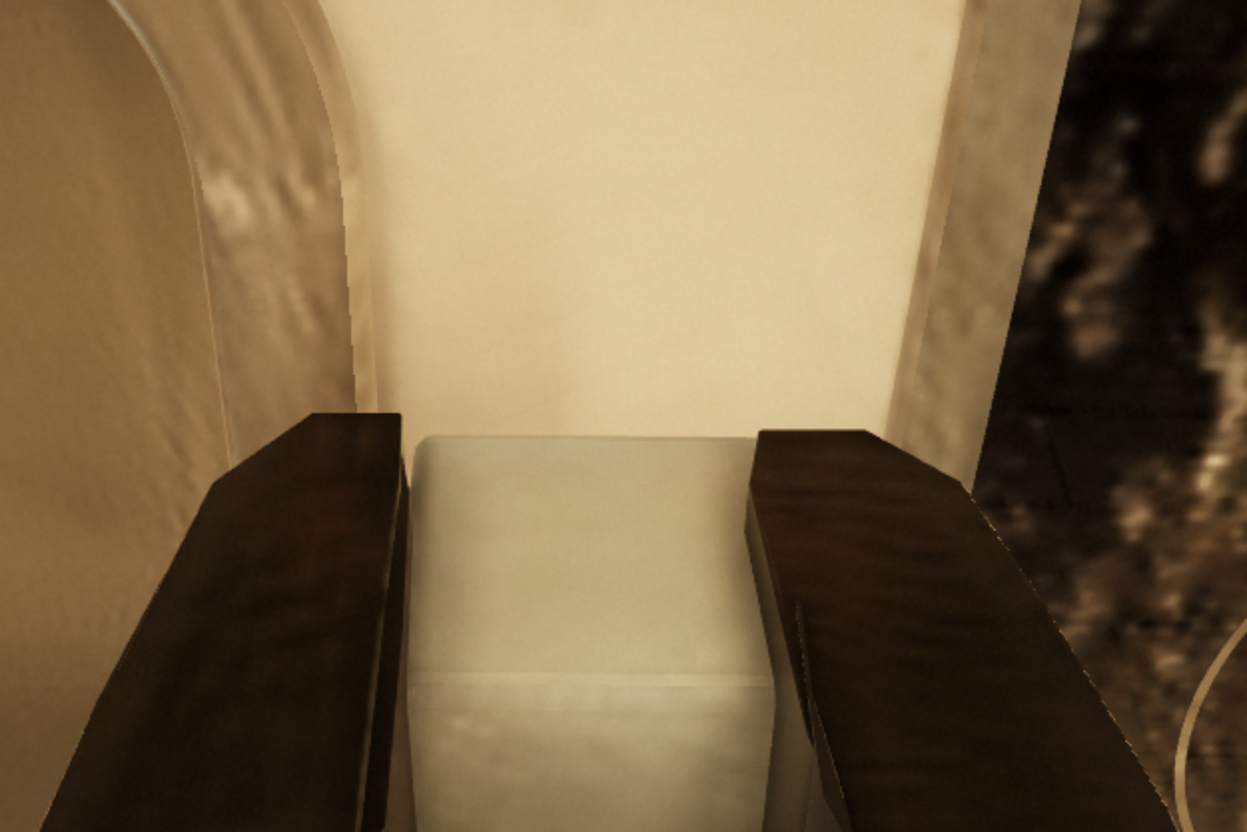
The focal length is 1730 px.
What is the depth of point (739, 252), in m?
0.155
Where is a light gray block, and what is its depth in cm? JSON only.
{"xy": [525, 673], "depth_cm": 9.7}
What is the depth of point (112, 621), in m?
0.275
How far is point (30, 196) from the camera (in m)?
0.228
